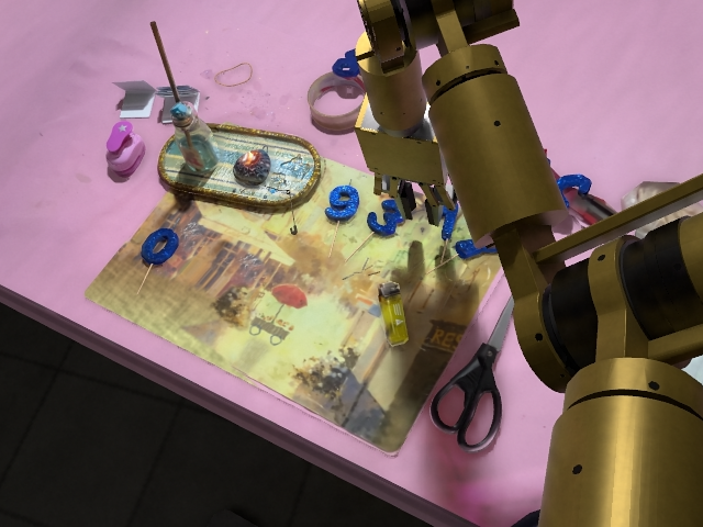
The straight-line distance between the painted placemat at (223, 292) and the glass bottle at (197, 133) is 9 inches.
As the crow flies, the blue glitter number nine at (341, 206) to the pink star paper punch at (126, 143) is 13 inches.
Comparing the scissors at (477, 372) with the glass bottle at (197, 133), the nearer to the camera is the scissors.
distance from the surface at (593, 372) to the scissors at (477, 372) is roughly 19 inches
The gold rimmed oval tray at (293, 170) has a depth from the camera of 41 inches.
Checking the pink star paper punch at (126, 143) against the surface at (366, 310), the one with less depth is the surface at (366, 310).
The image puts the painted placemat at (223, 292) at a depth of 38 inches.
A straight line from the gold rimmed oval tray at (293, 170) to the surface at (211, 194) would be 5 inches long.
